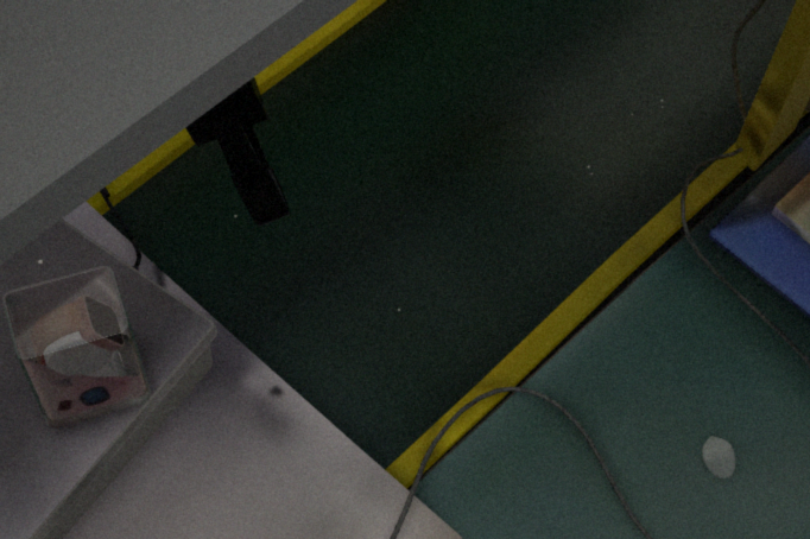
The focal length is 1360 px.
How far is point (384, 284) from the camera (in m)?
1.373
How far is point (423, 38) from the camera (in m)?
1.515
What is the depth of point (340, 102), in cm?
146.9
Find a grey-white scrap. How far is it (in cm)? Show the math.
Pixel: (723, 454)
Opposite edges: (718, 436), (718, 476)
Apparent span = 476 - 436 = 40 px
Real span ≈ 4.0 cm
Distance = focal length * real span / apparent span = 1360 * 4.0 / 40 = 136.0 cm
